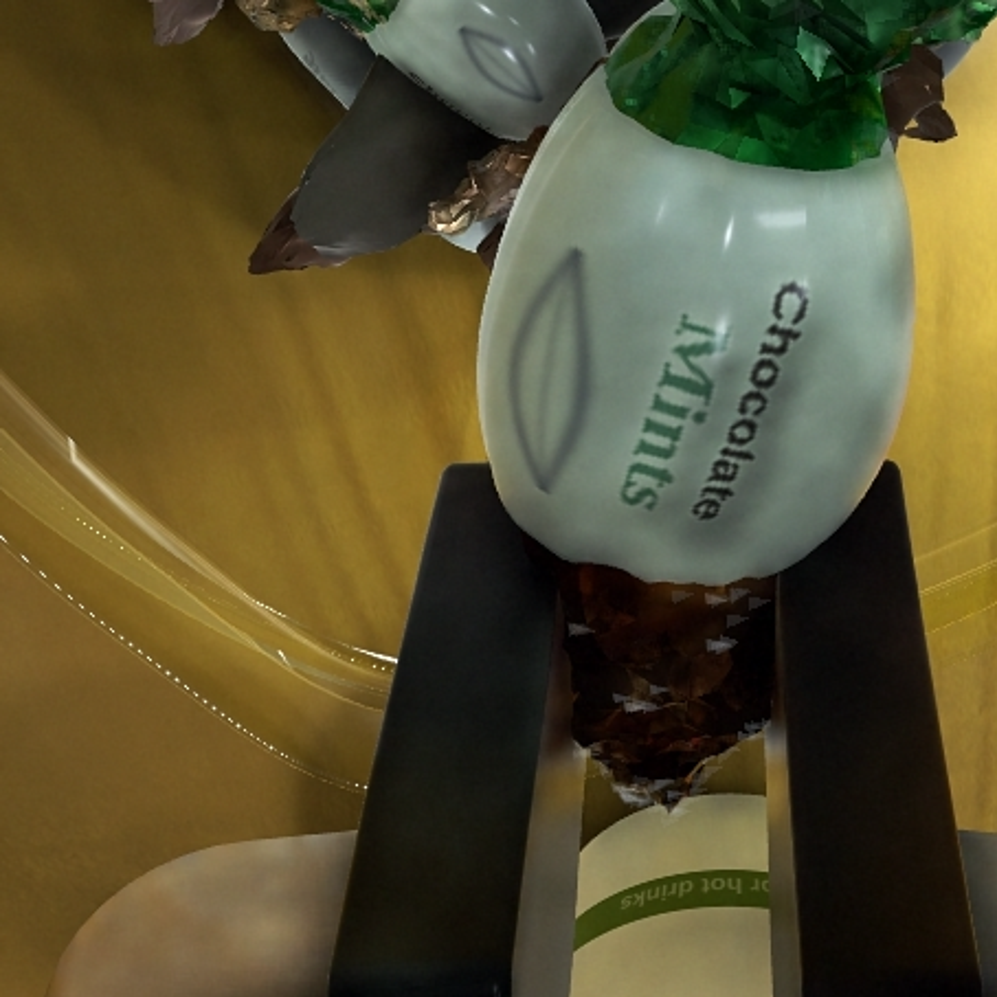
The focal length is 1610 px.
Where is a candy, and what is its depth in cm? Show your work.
Location: (734, 359)
Edge pixels: (477, 365), (897, 425)
Size in the image = √((897 − 477)² + (425 − 365)²) = 424 px
Real size ≈ 1.9 cm
Distance from the camera = focal length × real size ÷ size in the image = 1610 × 1.9 ÷ 424 = 7.2 cm
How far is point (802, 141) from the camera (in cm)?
6.5
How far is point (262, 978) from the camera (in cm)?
6.4
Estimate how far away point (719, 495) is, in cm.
7.2
